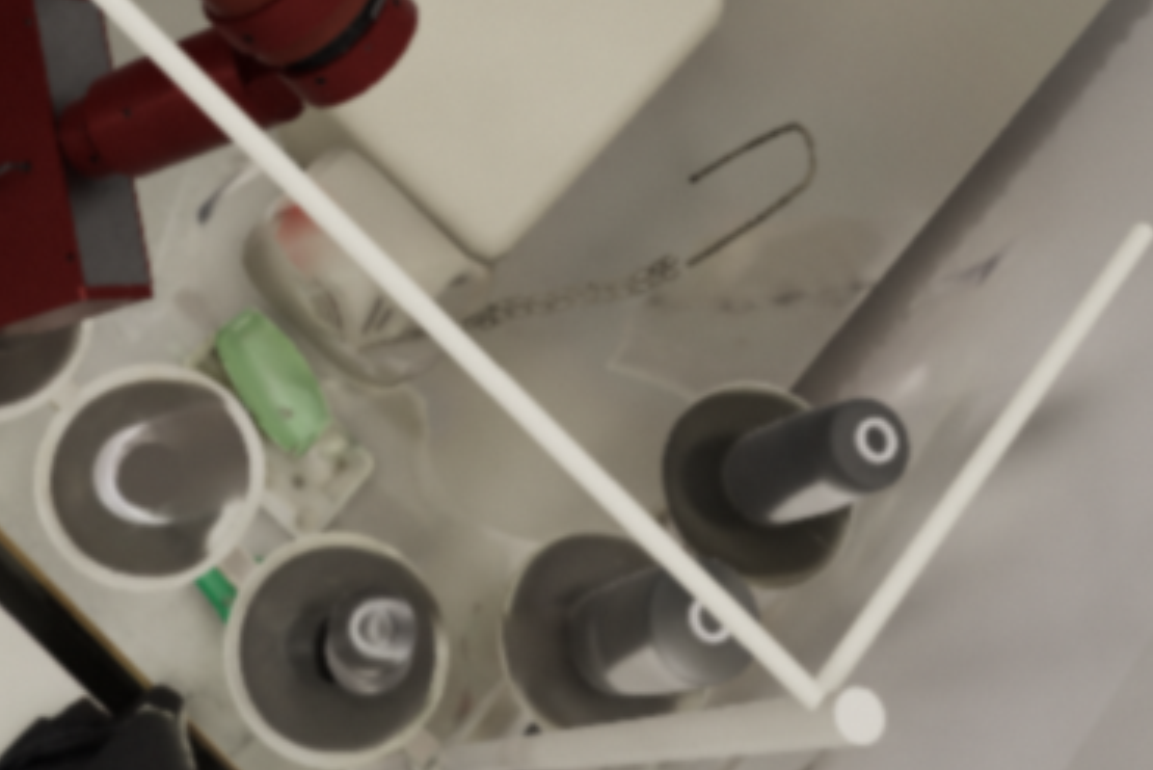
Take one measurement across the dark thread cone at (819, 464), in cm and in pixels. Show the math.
Actual span ≈ 5.6 cm
Edges: (802, 412), (835, 511)
Apparent span = √((835 - 802)² + (511 - 412)²) = 104 px
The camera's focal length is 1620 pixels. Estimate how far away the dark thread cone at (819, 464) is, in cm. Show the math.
Depth = focal length · actual span / apparent span = 1620 · 5.6 / 104 = 87.2 cm
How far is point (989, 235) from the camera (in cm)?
128.5
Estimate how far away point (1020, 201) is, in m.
1.293
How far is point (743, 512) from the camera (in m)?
0.930
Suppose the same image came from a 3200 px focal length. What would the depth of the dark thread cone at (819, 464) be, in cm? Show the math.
Depth = focal length · actual span / apparent span = 3200 · 5.6 / 104 = 172.3 cm
